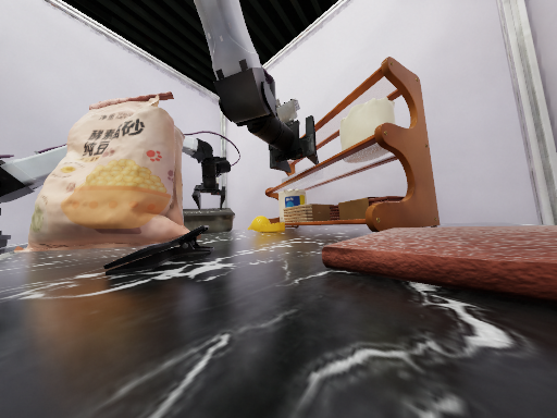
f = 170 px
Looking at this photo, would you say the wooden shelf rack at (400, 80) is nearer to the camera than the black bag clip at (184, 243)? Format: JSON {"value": false}
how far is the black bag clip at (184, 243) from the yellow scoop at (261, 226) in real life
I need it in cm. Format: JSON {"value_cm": 34.7}
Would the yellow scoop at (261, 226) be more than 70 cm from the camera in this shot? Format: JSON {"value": false}
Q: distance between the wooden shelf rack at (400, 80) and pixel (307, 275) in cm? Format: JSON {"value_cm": 40.6}
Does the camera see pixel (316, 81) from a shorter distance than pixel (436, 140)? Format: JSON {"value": false}
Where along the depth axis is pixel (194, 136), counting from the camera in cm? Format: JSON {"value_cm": 103.4}
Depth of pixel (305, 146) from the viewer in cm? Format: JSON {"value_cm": 40.6}
